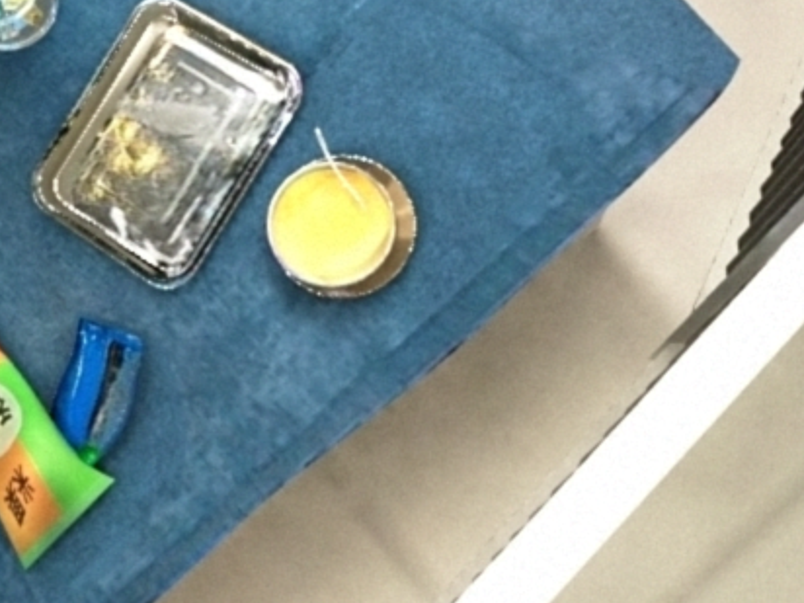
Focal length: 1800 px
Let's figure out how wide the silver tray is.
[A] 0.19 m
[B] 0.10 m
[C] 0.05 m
[A]

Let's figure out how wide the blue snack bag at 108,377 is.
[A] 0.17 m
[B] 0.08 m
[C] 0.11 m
[B]

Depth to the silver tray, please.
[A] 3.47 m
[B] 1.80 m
[B]

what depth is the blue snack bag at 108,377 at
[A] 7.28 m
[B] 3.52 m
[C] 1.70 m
[C]

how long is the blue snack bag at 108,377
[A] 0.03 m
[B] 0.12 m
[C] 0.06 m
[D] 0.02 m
[B]

